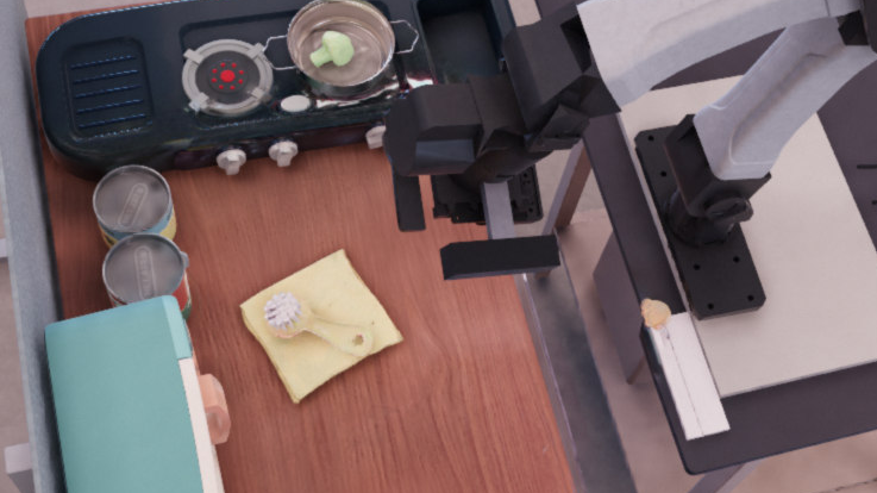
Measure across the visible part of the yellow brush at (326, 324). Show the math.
Actual size ~ 9.8 cm
Edge pixels: (264, 310), (374, 336)
Size in pixels = sqrt((374 - 264)**2 + (336 - 310)**2) = 113 px
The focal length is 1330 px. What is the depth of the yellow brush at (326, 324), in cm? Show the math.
Depth = focal length * actual size / size in pixels = 1330 * 9.8 / 113 = 115.3 cm
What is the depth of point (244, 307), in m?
1.165
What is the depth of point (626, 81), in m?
0.911
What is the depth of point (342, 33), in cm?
125.9
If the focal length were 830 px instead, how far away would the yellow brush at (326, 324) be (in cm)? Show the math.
Depth = focal length * actual size / size in pixels = 830 * 9.8 / 113 = 72.0 cm
